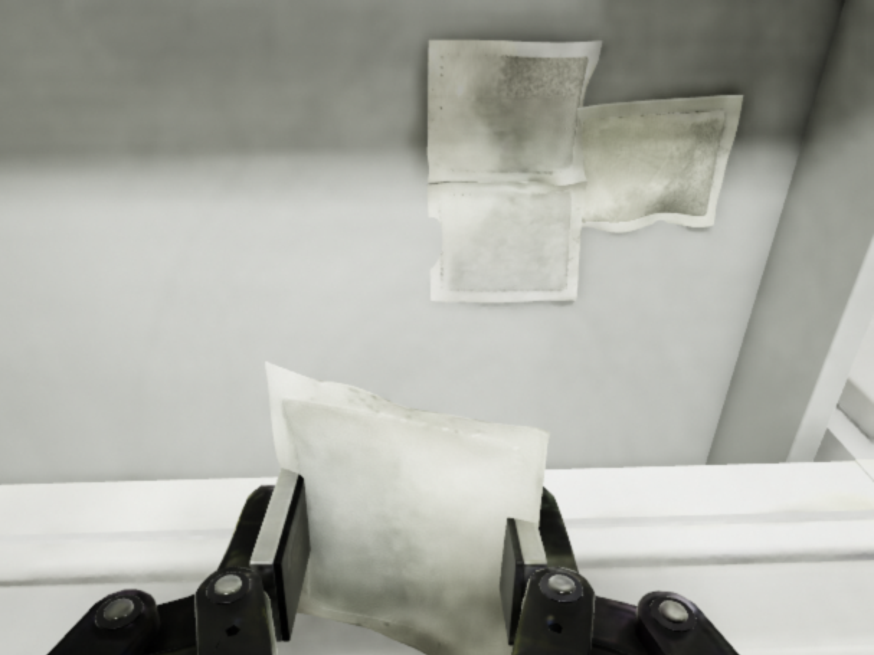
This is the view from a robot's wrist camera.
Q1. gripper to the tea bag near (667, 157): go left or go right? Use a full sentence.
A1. With the gripper as reference, the tea bag near (667, 157) sits to the right.

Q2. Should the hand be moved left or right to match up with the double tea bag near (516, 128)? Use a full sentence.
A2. Relative to my fingers, the double tea bag near (516, 128) is on my right.

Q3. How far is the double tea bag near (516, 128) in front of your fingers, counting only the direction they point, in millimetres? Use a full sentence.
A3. Projected onto the approach axis, the distance from the fingertips to the double tea bag near (516, 128) comes to 169 millimetres.

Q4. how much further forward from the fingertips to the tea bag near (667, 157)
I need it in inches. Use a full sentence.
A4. Moving straight along its axis, the tool tip reaches the level of the tea bag near (667, 157) after 6.8 inches.

